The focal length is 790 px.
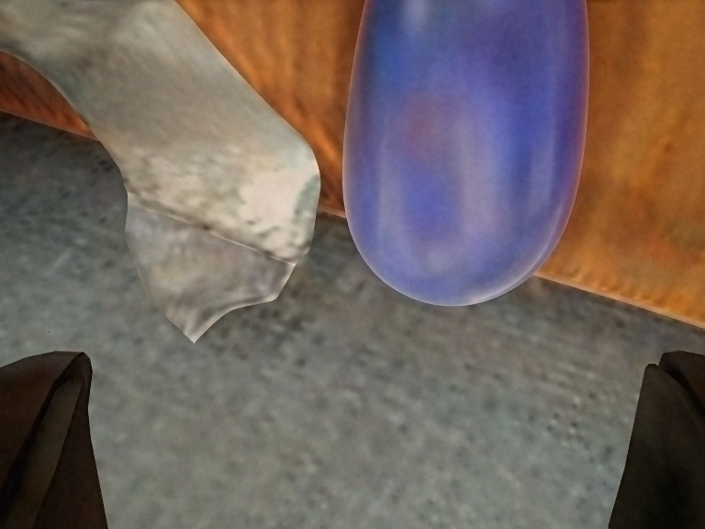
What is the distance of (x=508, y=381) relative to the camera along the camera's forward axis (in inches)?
7.08

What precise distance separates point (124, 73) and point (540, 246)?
0.105 meters

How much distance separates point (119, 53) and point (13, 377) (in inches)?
4.83

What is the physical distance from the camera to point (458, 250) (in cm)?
12.0

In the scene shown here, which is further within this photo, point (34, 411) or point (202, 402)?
point (202, 402)

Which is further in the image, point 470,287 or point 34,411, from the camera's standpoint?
point 470,287

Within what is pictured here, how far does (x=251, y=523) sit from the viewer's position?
0.506ft

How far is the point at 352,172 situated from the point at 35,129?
0.474ft

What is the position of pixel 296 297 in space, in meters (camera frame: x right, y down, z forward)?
(-0.014, 0.008, 0.194)

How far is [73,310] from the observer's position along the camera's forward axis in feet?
0.615

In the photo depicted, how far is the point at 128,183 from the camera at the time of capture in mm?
204

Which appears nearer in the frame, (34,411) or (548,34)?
(34,411)

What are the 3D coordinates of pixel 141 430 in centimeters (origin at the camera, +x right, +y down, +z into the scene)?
(-4.5, 3.5, 16.7)

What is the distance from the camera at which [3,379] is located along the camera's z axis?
0.213 ft

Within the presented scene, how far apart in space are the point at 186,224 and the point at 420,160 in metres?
0.104

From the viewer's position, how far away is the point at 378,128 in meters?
0.114

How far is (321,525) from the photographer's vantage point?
0.154 m
